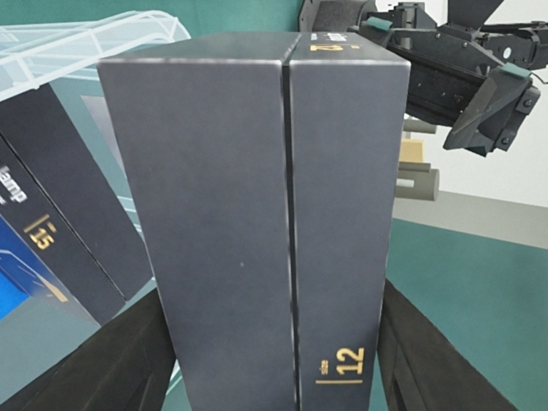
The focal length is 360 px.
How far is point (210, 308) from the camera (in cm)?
8.4
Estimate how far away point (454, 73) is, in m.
0.27
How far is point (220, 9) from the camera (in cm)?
41.9
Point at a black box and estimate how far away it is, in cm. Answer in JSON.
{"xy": [259, 120], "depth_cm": 6.3}
